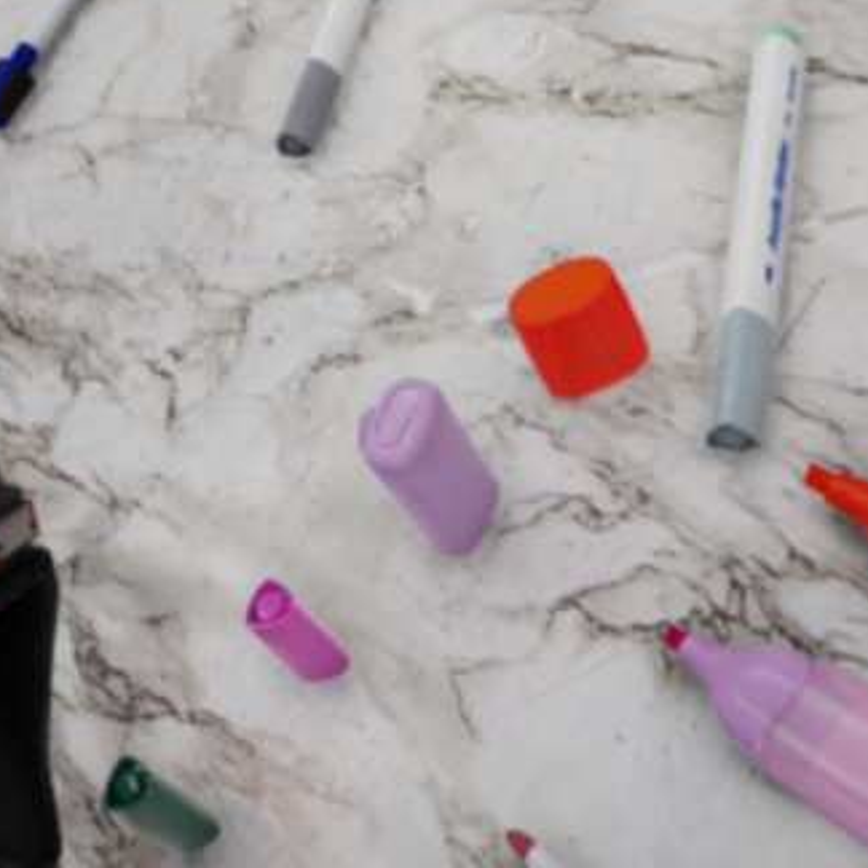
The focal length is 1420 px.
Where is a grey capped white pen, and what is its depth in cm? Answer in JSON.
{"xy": [780, 132], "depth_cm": 35.2}
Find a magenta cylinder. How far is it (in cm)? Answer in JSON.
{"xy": [277, 612], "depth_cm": 31.2}
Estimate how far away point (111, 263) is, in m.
0.452
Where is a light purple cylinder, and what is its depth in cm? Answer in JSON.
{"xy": [438, 488], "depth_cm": 31.4}
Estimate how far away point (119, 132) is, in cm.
49.1
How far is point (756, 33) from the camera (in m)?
0.387
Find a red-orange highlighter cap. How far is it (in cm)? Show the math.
Pixel: (588, 344)
Edge pixels: (527, 352), (629, 301)
Size in the image = sqrt((629 - 527)^2 + (352 - 301)^2) = 114 px
Actual size: about 2.6 cm
Distance = focal length * actual size / size in the image = 1420 * 2.6 / 114 = 32.4 cm
